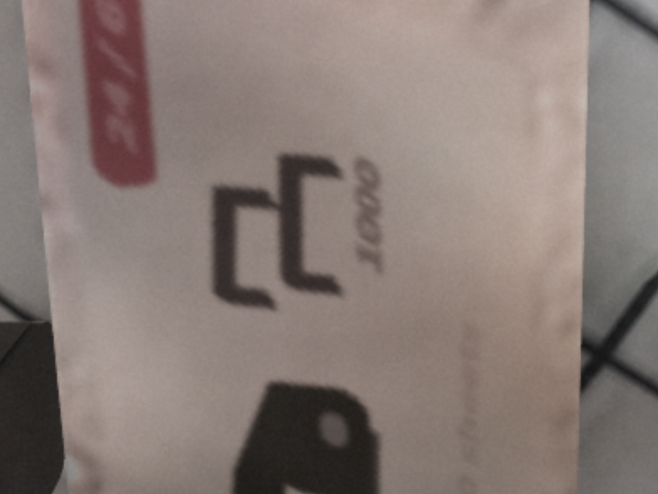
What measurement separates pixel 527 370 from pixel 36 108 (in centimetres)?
6.2

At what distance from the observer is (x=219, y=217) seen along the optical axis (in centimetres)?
12.4

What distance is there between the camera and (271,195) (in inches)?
4.87

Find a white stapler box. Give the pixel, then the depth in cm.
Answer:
(358, 301), 12.7 cm

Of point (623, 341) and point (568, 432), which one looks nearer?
point (568, 432)

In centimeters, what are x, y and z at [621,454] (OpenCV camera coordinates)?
(5.1, 3.6, 19.6)

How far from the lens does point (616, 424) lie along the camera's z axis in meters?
0.194

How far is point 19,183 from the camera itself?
0.600 ft

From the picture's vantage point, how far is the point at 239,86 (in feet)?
0.394

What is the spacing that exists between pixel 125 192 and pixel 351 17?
0.031 m

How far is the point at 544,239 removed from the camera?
0.125 metres

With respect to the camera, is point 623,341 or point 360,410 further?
point 623,341

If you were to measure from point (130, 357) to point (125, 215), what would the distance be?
0.017 m

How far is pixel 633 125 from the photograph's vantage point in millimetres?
178

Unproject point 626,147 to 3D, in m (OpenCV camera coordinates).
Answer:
(0.048, -0.016, 0.179)

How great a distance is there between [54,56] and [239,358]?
39mm

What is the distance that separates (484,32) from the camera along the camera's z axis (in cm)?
11.8
